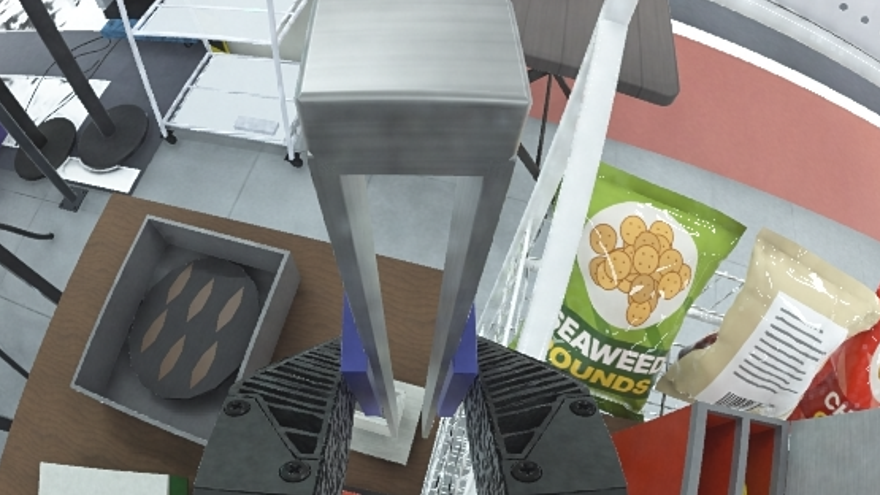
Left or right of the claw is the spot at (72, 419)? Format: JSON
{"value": "left"}
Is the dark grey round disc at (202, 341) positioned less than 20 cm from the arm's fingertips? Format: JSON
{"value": false}
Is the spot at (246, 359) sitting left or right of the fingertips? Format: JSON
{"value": "left"}
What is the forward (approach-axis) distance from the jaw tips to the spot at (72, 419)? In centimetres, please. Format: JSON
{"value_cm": 20.9}
